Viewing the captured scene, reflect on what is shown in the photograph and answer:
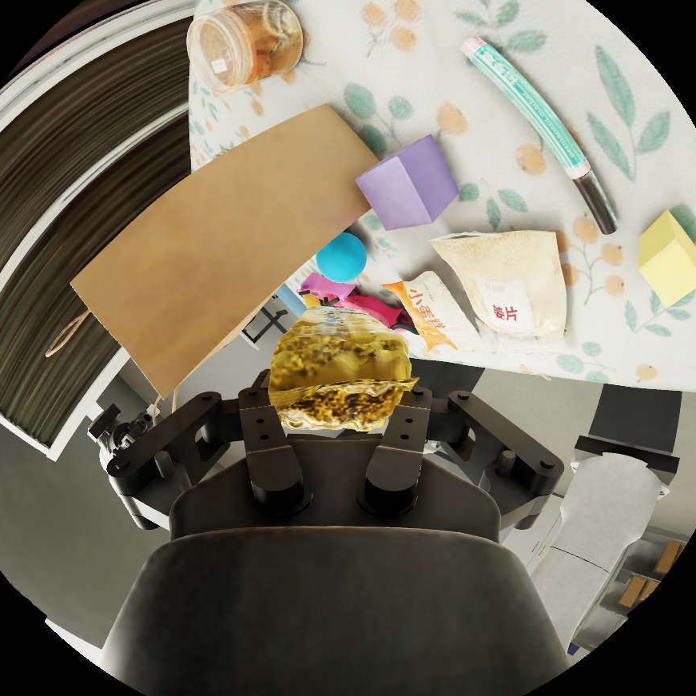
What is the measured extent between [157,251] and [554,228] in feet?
0.924

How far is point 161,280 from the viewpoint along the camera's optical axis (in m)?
0.159

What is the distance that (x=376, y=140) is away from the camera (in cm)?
19.7

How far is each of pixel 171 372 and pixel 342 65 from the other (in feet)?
0.866

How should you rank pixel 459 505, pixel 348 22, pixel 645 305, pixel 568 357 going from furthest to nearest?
pixel 568 357 → pixel 645 305 → pixel 348 22 → pixel 459 505

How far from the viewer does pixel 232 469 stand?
0.227 ft

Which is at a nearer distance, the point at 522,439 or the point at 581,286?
the point at 522,439

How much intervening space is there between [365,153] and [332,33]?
114 mm

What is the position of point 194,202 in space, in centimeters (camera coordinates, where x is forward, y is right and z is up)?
(15.9, -10.6, 10.0)

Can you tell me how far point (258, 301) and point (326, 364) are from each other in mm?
91

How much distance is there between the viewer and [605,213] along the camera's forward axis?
106 millimetres

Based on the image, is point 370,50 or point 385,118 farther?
point 385,118

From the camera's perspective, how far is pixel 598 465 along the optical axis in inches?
10.21

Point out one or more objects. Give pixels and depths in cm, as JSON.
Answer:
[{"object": "yellow cube", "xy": [647, 258], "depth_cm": 9.0}, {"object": "clear round jar", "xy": [268, 49], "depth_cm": 12.0}, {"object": "purple cube", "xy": [394, 186], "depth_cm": 17.1}, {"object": "brown paper bag", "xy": [296, 204], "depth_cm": 19.0}, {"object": "gold snack pack", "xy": [345, 365], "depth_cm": 11.6}, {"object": "clear snack bag", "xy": [515, 271], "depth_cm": 17.8}]

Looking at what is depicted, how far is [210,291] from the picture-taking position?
0.172 metres

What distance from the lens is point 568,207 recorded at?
135mm

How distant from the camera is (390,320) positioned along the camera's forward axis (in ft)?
1.344

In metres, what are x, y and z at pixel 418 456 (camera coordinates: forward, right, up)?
(0.065, 0.017, -0.027)
